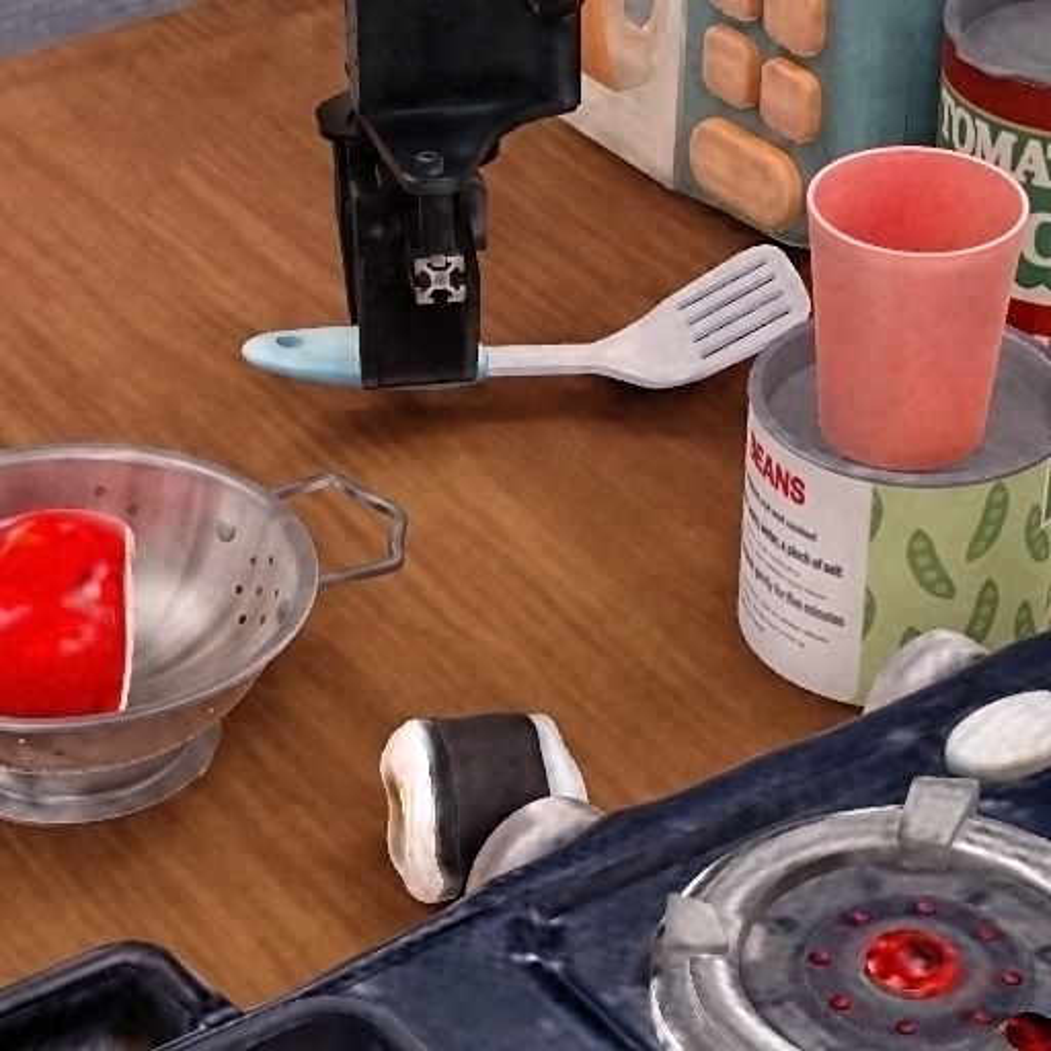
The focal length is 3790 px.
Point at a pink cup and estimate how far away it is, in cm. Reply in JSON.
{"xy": [879, 388], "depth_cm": 72.4}
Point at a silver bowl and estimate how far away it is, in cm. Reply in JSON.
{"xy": [232, 514], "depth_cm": 74.7}
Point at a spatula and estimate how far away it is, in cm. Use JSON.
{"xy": [623, 356], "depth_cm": 83.4}
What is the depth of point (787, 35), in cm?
85.5
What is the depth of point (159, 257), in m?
0.891
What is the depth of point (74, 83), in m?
0.963
